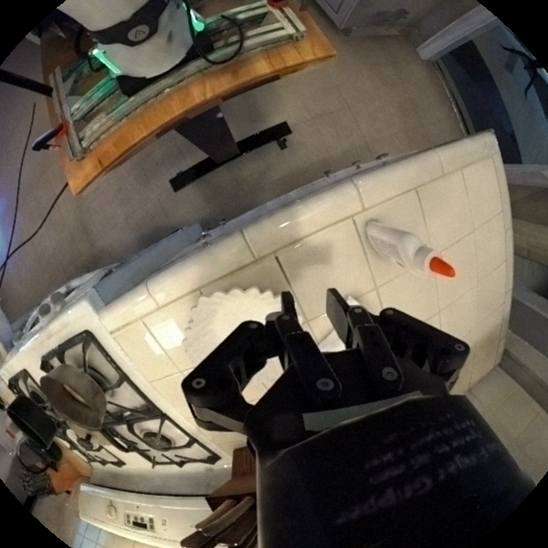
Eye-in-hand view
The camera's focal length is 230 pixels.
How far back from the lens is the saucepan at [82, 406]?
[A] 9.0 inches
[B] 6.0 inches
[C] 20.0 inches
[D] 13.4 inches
D
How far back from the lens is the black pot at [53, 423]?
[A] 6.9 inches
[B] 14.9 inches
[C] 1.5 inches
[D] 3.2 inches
B
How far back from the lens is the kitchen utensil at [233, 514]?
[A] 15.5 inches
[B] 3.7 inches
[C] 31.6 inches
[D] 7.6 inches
D
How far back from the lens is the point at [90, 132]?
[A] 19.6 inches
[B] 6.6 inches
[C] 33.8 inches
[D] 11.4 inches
D
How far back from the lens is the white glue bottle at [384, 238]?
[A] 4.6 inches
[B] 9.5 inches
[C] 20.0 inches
B
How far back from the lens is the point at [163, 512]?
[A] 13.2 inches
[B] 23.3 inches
A
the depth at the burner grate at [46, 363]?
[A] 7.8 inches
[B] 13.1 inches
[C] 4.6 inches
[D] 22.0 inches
B
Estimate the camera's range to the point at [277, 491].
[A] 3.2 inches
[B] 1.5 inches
B
